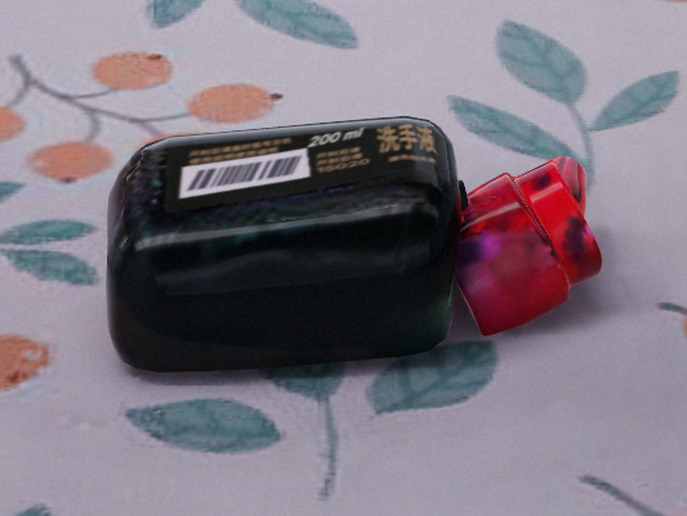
camera proximity point (187, 96) vs the black bottle located at (232, 283) = The black bottle located at (232, 283).
real distance point (645, 275) to point (155, 385) = 118 mm.
point (650, 382) distance to camera = 721 mm.
farther target (point (422, 87), point (155, 385)) = Point (422, 87).
sensor-to-point (556, 167) distance = 740 mm.
line length point (556, 167) to the black bottle located at (232, 283) = 80 mm.
